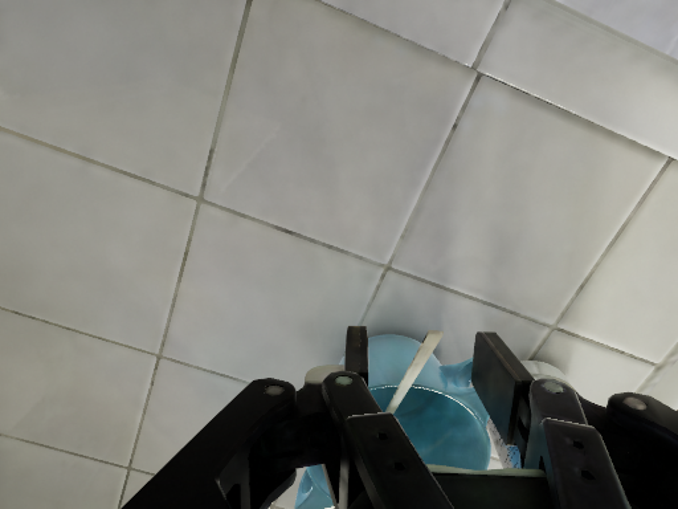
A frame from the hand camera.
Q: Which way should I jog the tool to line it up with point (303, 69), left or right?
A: left
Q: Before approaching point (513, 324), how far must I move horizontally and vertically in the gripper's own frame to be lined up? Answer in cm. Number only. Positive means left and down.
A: (-7.5, 3.2)
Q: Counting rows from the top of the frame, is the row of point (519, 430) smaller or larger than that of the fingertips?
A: Larger.
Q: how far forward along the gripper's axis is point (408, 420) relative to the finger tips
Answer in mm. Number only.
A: 105
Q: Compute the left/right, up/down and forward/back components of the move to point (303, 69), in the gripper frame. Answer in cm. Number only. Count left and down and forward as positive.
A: (4.9, -11.1, 7.6)
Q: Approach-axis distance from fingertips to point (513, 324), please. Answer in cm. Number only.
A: 10.2
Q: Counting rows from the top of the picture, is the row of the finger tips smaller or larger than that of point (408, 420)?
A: Smaller.
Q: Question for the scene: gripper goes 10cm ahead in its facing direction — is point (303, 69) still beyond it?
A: No.
